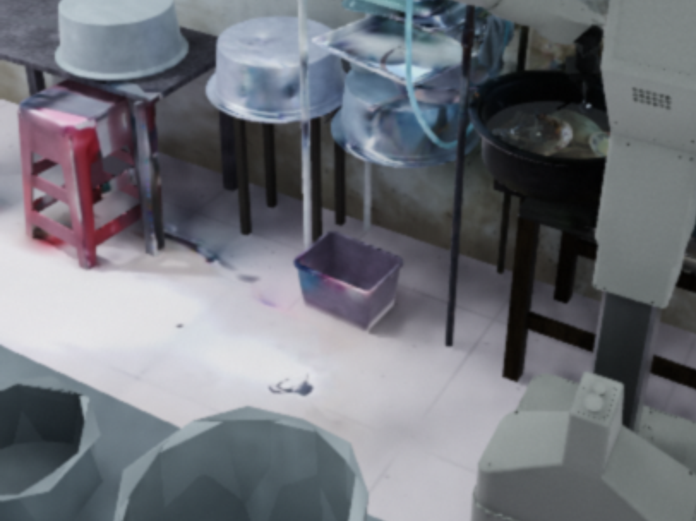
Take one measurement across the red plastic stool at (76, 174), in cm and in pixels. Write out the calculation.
True size ≈ 37.4 cm
Edges: (22, 180), (135, 169)
Size in pixels = √((135 - 22)² + (180 - 169)²) = 114 px
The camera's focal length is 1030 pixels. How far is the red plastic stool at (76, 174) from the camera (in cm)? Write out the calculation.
Distance = focal length · true size / size in pixels = 1030 · 37.4 / 114 = 337.9 cm
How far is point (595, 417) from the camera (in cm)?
212.3
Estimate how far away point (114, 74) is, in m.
3.342
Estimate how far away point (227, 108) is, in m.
3.181
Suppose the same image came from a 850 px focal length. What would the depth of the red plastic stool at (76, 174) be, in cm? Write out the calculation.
Distance = focal length · true size / size in pixels = 850 · 37.4 / 114 = 278.9 cm
